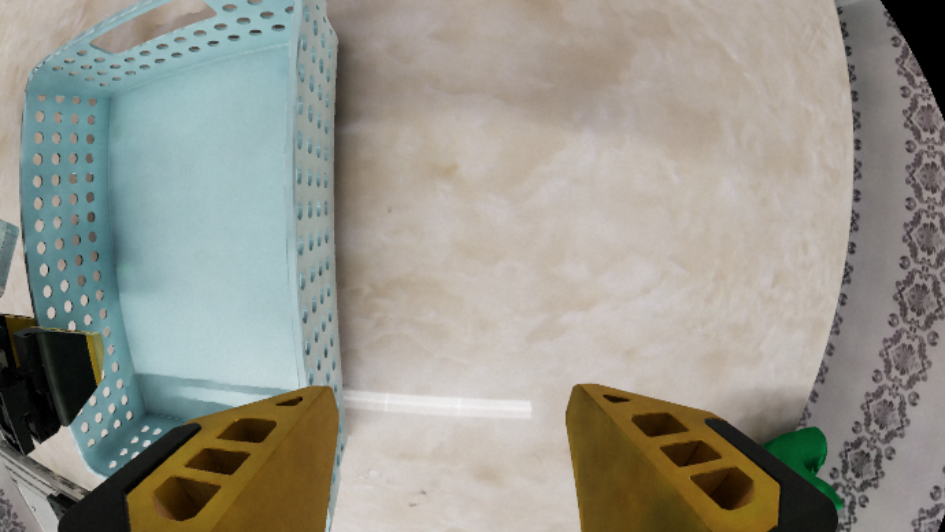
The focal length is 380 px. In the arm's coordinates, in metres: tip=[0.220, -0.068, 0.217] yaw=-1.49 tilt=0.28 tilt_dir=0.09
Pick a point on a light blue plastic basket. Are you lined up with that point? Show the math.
Light blue plastic basket: at (260, 218)
Going straight down, the gripper lands at: (448, 287)
Gap right in the picture ~ -0.115 m
Gap up in the picture ~ 0.046 m
Picture right, in the arm's axes = (cos(yaw), sin(yaw)) = (cos(-1.49), sin(-1.49)) = (0.081, -0.997)
Picture up, in the arm's axes = (-sin(yaw), cos(yaw)) = (0.997, 0.081)
Move = gap right * picture right + gap up * picture up = -0.115 * (0.081, -0.997) + 0.046 * (0.997, 0.081) = (0.037, 0.118) m
Target = tip + move = (0.220, -0.068) + (0.037, 0.118) = (0.257, 0.050) m
Length of the move = sqrt(0.037**2 + 0.118**2) = 0.124 m
Lined up (within 0.02 m)? 0.124 >= 0.02, so no
